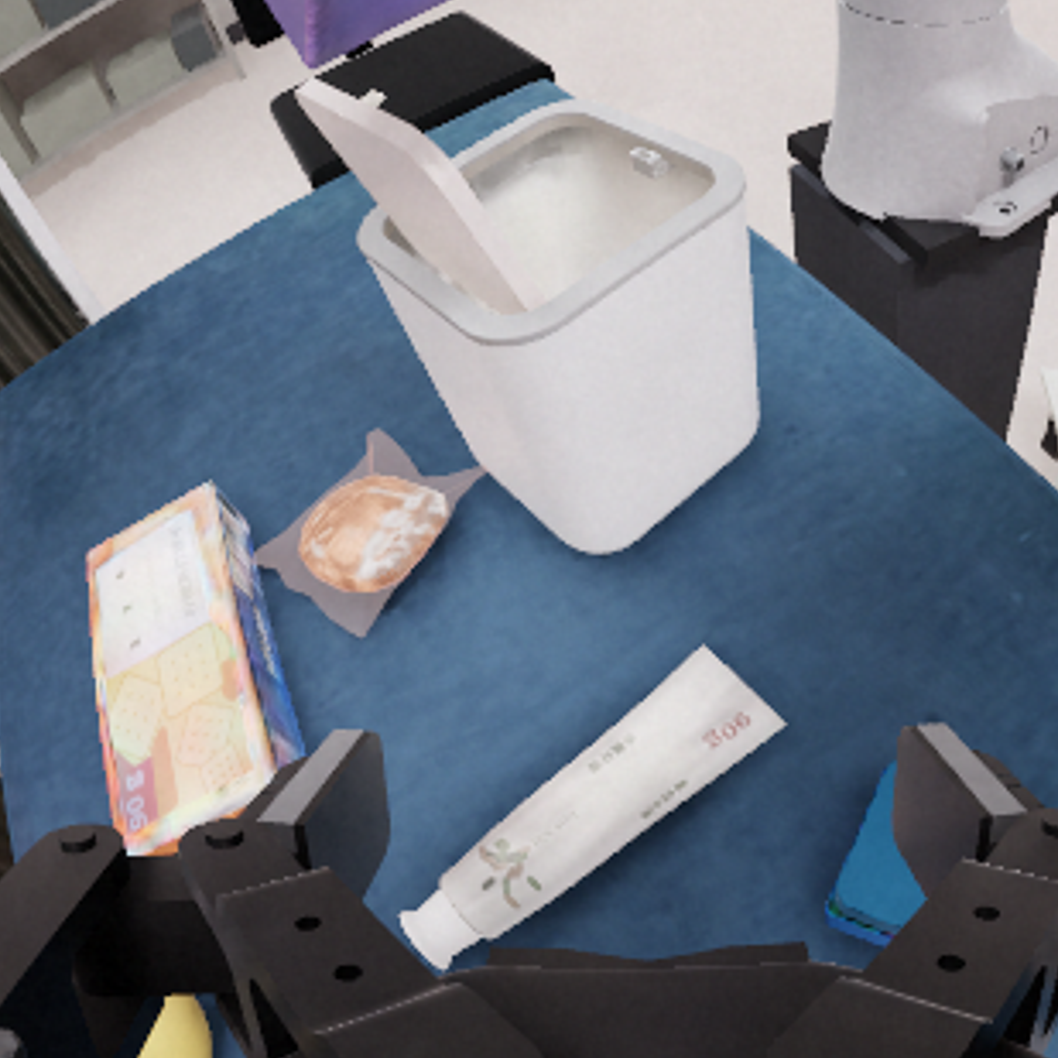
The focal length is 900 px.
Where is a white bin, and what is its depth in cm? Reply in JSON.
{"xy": [556, 217], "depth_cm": 46.8}
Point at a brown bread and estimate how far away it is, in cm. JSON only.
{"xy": [371, 518], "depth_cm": 46.1}
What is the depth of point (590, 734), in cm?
40.0
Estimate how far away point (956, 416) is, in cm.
47.6
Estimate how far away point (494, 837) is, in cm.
35.0
